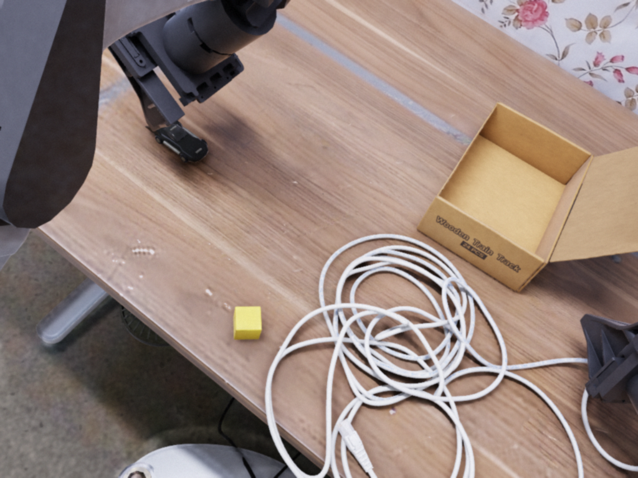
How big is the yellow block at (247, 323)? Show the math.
Real size: about 3.3 cm
Opposite edges: (247, 306), (247, 339)
Apparent size = 339 - 306 = 33 px
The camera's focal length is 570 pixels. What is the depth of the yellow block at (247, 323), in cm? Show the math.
Distance = focal length * real size / apparent size = 570 * 3.3 / 33 = 57.0 cm
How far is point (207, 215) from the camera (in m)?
0.630
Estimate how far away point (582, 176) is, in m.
0.690
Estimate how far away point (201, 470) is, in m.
0.951
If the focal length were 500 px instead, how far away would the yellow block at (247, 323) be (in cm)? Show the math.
Distance = focal length * real size / apparent size = 500 * 3.3 / 33 = 50.0 cm
